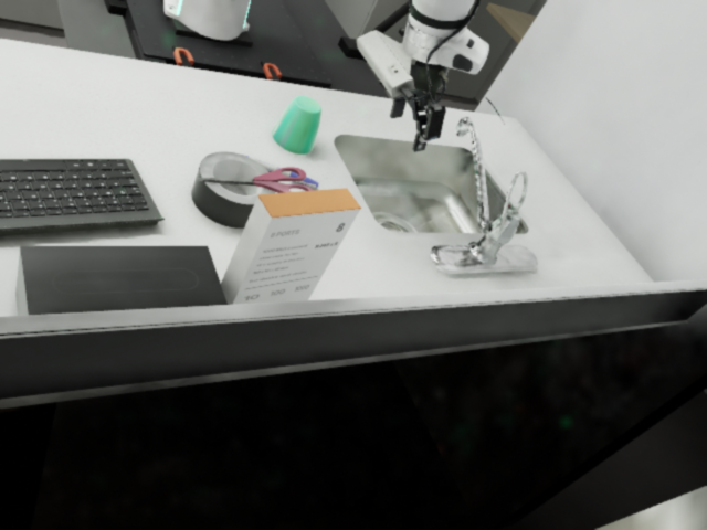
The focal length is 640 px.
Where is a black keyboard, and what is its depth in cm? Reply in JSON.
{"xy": [32, 203], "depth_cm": 78.2}
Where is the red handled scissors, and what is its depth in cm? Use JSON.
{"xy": [273, 178], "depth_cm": 95.1}
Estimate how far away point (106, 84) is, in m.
1.029
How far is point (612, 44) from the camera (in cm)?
140.5
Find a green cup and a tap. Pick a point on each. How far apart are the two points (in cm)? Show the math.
Green cup: at (296, 119), depth: about 108.1 cm
Tap: at (508, 218), depth: about 105.1 cm
Difference across the image: about 39.1 cm
Depth difference = 108.1 - 105.1 = 3.0 cm
Straight-line distance = sqrt(difference across the image^2 + depth difference^2) = sqrt(39.1^2 + 3.0^2) = 39.2 cm
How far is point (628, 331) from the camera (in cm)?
139.8
